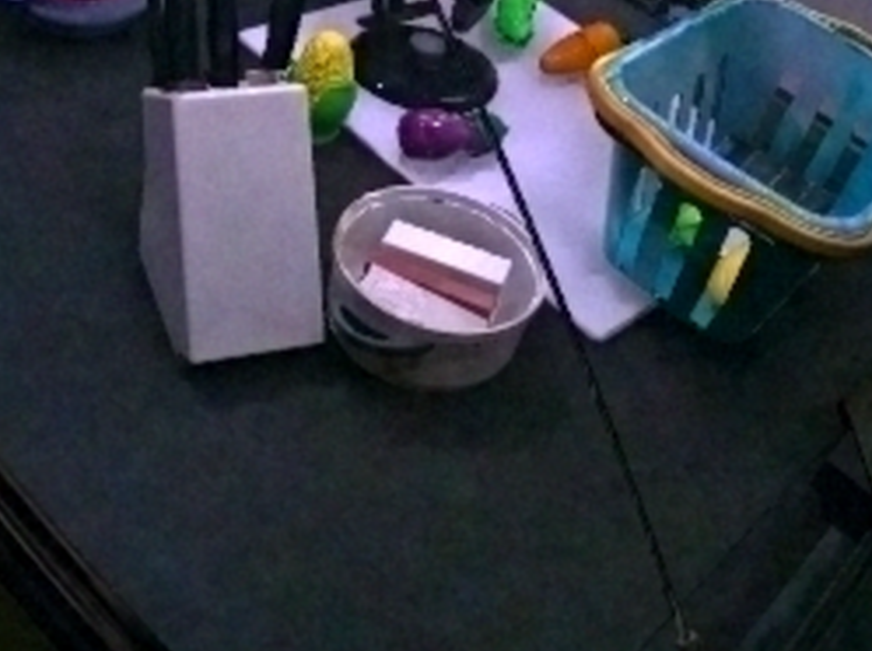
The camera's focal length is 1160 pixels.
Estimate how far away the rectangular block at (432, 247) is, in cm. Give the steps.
Physical span: about 7.5 cm
Edges: (392, 222), (503, 292)
Span in the image = sqrt((503 - 392)^2 + (292 - 222)^2) = 131 px
Depth = focal length * physical span / span in the image = 1160 * 7.5 / 131 = 66.4 cm
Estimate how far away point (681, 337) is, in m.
0.68
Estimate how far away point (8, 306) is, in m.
0.62
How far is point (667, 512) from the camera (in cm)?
57.2
